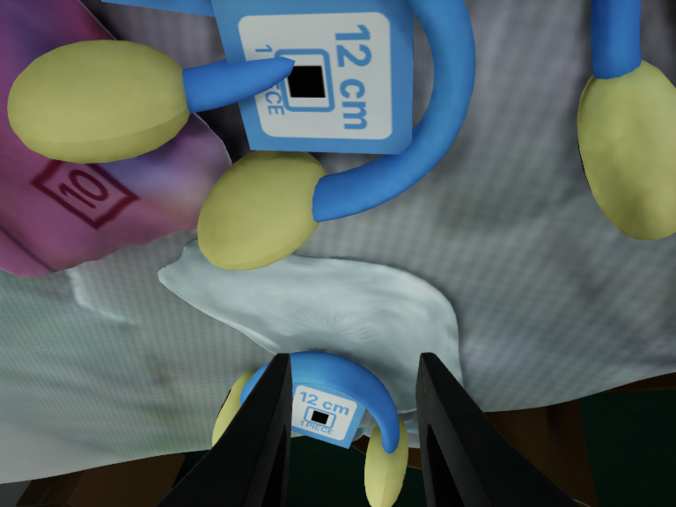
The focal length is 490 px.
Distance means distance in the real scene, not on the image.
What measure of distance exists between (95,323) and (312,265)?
169mm

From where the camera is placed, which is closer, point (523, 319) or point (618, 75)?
point (618, 75)

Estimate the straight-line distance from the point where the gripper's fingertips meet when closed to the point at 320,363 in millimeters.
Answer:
128

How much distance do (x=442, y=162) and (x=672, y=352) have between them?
13.0 cm

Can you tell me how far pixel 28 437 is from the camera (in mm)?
509

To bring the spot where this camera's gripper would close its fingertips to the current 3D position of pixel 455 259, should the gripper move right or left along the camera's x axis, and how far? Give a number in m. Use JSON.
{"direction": "right", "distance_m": 0.042}

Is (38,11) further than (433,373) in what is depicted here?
Yes

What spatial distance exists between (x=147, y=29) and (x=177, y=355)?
204 millimetres

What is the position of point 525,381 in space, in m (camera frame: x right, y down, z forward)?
(0.092, 0.063, 0.237)

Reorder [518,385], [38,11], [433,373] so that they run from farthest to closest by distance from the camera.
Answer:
[518,385], [38,11], [433,373]

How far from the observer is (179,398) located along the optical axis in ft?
1.14

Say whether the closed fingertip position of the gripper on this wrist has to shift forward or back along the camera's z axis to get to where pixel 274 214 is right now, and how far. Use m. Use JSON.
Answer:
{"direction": "forward", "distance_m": 0.027}

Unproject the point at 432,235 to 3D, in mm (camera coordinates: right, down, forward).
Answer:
(36, -7, 186)

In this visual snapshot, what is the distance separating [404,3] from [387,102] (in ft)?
0.08

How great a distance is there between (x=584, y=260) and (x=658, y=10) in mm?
86

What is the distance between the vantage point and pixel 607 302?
0.619 feet

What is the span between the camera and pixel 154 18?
150 mm

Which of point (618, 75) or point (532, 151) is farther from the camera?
point (532, 151)

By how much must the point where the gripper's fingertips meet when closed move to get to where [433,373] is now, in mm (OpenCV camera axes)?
(15, -3, -15)

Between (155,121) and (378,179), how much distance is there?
0.194 ft

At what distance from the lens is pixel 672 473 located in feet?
5.20

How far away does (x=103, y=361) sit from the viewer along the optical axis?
334 mm

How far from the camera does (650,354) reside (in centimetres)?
20.3

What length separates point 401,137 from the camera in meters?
0.13

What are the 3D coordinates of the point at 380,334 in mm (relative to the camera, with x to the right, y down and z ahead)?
(20, 38, 229)

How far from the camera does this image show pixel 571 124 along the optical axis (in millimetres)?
143

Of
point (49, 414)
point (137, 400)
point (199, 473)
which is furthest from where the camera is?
point (49, 414)
